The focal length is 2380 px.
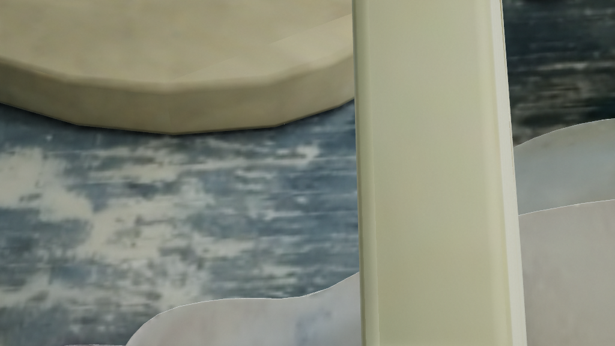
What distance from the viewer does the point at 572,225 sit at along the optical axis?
2.277 feet

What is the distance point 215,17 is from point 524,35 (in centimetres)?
10.8

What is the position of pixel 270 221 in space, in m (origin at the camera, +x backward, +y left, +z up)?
(-0.769, 0.012, -0.016)

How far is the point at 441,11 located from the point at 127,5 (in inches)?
17.89

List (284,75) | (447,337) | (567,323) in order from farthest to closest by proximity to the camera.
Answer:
(284,75) → (567,323) → (447,337)

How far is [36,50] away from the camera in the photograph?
0.816 meters

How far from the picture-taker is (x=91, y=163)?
0.802m

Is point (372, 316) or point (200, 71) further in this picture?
point (200, 71)

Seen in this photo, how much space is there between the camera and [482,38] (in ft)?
1.255

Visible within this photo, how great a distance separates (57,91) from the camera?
809 millimetres

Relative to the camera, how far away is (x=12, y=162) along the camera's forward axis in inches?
31.80

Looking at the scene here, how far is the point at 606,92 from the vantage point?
0.799 metres

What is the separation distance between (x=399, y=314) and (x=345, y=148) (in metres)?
0.435

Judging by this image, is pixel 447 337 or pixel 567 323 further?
pixel 567 323

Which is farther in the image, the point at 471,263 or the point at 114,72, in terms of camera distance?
the point at 114,72

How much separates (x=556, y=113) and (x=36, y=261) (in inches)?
7.05

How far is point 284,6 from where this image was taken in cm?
81.9

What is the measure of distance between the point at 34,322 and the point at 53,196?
6.0cm

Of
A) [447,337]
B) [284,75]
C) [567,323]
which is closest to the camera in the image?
[447,337]

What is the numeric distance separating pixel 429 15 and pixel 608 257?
30.8cm

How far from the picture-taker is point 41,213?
78.6 centimetres

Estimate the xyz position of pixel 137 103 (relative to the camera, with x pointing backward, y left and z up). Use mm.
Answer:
(-800, 57, 23)

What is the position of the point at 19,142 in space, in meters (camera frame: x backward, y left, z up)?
(-0.816, 0.099, 0.011)
